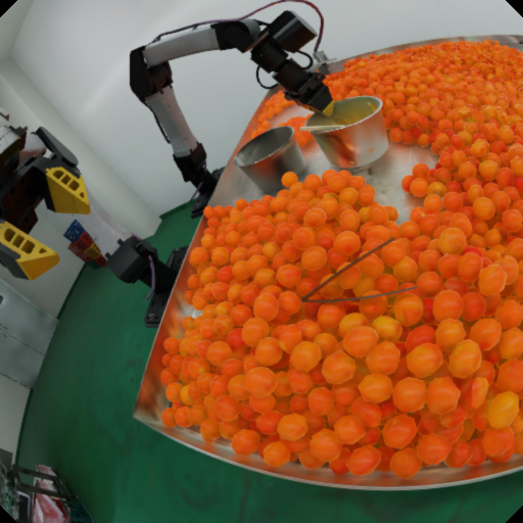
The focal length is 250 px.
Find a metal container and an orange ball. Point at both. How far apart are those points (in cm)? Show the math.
Metal container: pixel (361, 124), depth ≈ 33.0 cm
Orange ball: pixel (254, 332), depth ≈ 25.5 cm
Difference in the image plane ≈ 34.0 cm
Depth difference = 33.0 − 25.5 = 7.5 cm
Total distance = √(difference in the image plane² + depth difference²) = √(34.0² + 7.5²) = 34.8 cm
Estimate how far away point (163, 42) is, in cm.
32.9
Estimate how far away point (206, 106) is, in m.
1.92
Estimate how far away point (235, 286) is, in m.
0.34
